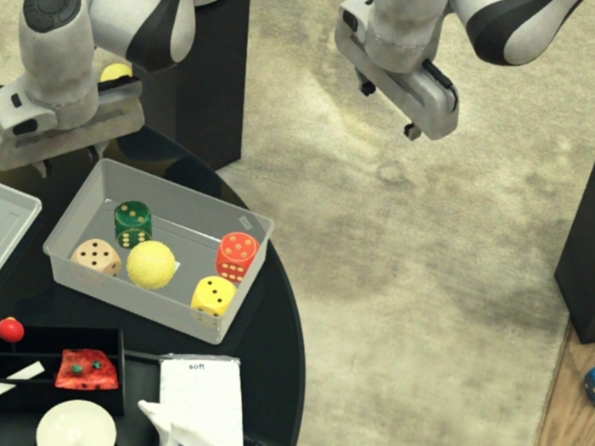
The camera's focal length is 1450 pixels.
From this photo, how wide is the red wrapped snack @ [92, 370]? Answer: Maybe 7 cm.
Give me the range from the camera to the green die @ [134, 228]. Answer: The depth is 194 cm.
